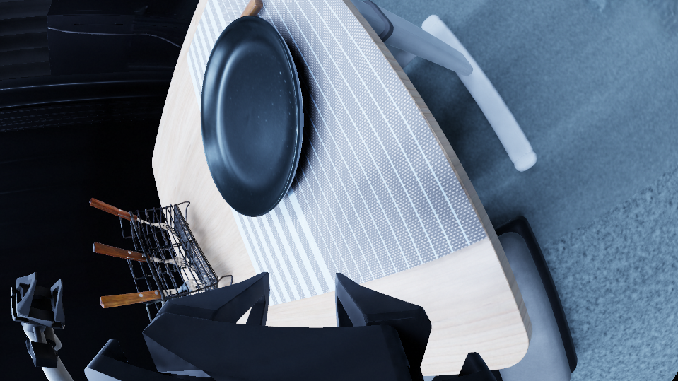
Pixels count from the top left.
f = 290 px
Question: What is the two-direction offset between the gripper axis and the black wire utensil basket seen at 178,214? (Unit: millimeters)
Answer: left by 259 mm, down by 96 mm

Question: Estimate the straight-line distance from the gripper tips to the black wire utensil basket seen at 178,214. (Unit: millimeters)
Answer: 448 mm

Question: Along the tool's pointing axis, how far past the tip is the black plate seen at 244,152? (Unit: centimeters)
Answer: 18.9 cm

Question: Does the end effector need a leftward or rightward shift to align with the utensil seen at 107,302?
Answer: left

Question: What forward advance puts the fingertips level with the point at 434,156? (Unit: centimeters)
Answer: 3.1 cm

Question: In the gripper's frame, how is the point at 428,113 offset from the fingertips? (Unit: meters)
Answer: right by 0.082 m, up by 0.091 m, forward by 0.049 m

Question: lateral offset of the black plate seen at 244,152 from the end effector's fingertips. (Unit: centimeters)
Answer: left by 7.5 cm

